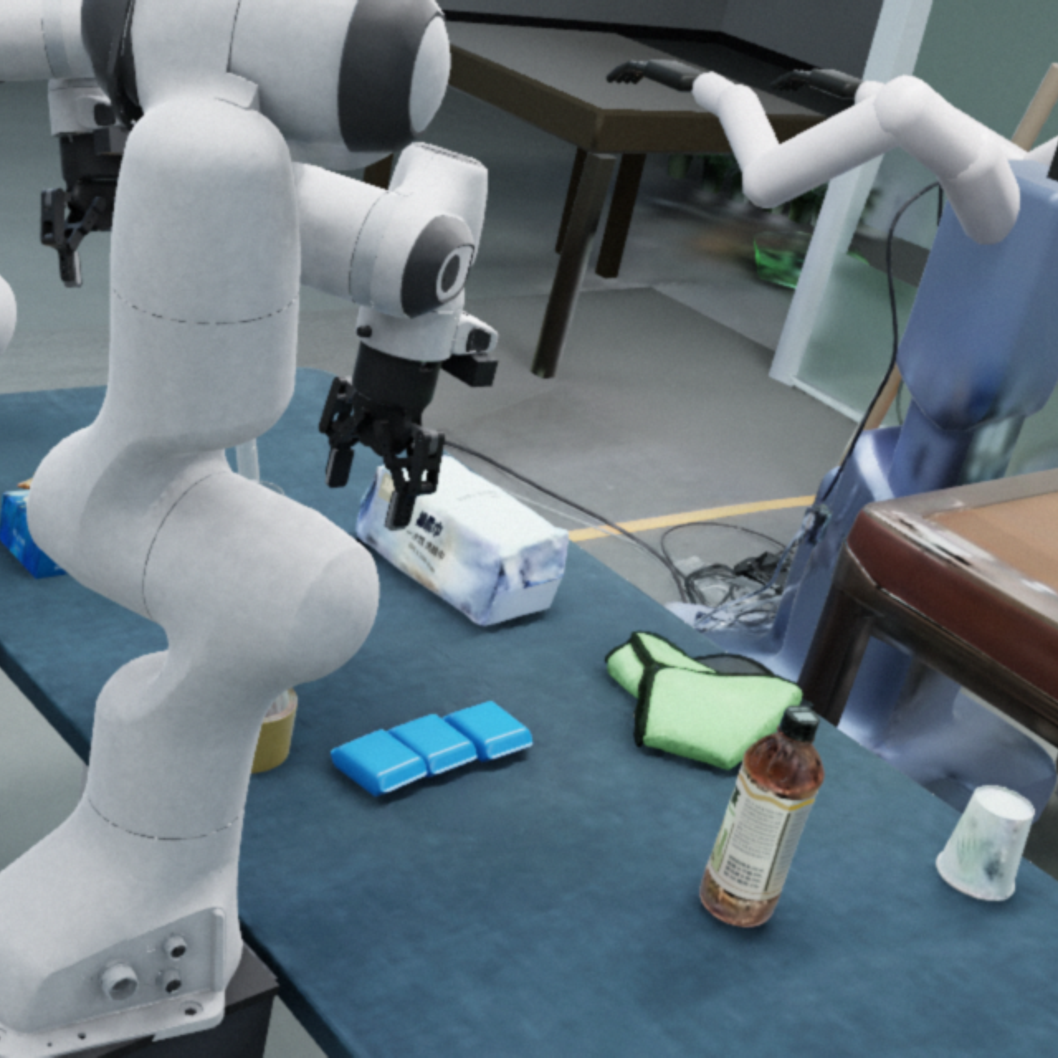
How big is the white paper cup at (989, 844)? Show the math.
True span ≈ 10.4 cm
Edges: (965, 894), (1016, 792)
Span in pixels = √((1016 − 965)² + (894 − 792)²) = 114 px
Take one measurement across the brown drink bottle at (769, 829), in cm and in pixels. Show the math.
True span ≈ 6.3 cm
Edges: (725, 815), (798, 839)
Span in pixels = √((798 − 725)² + (839 − 815)²) = 77 px
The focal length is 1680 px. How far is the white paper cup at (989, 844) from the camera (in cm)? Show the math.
Distance = focal length × true span ÷ span in pixels = 1680 × 10.4 ÷ 114 = 153.3 cm
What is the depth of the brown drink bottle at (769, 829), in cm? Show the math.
Distance = focal length × true span ÷ span in pixels = 1680 × 6.3 ÷ 77 = 137.5 cm
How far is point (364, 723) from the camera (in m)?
1.574
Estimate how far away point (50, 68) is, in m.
1.708
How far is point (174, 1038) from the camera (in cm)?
119.9
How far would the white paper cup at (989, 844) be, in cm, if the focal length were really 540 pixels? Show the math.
Distance = focal length × true span ÷ span in pixels = 540 × 10.4 ÷ 114 = 49.3 cm
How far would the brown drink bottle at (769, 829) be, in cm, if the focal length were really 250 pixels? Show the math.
Distance = focal length × true span ÷ span in pixels = 250 × 6.3 ÷ 77 = 20.5 cm
